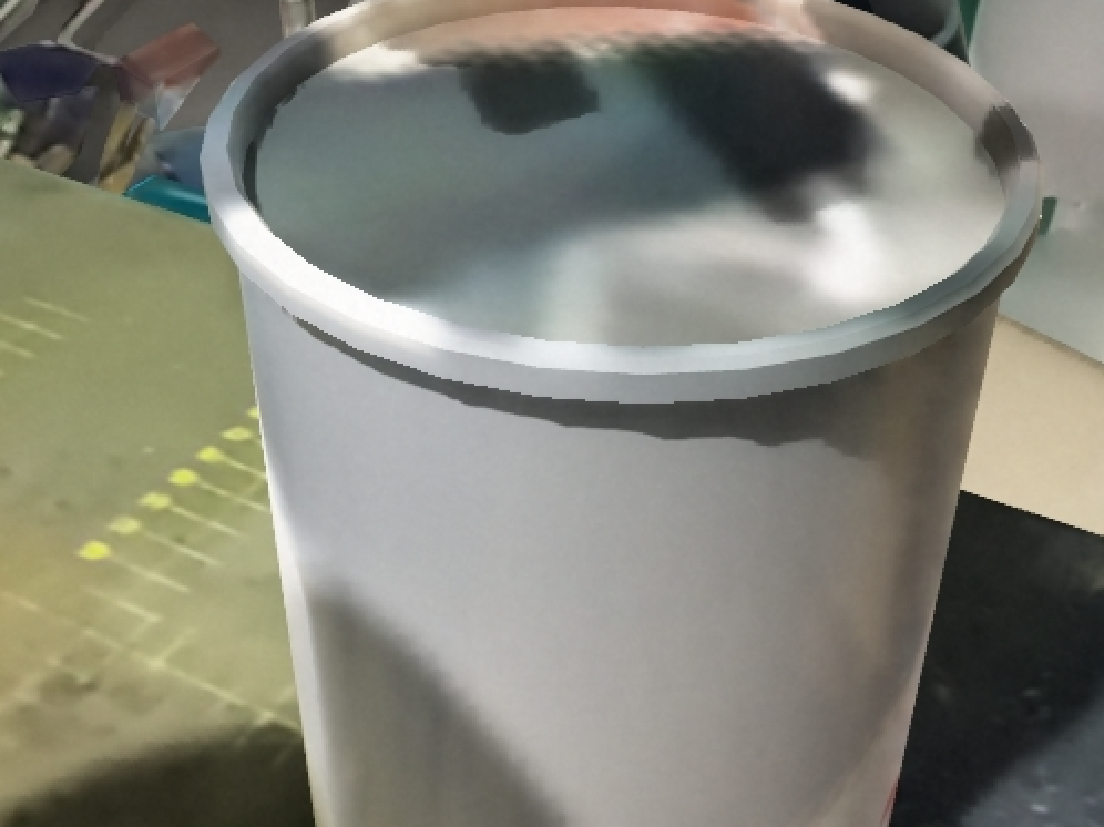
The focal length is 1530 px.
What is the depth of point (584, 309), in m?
0.191
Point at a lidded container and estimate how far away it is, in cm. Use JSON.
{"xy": [570, 380], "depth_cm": 17.3}
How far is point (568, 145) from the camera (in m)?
0.226
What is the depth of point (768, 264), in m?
0.201
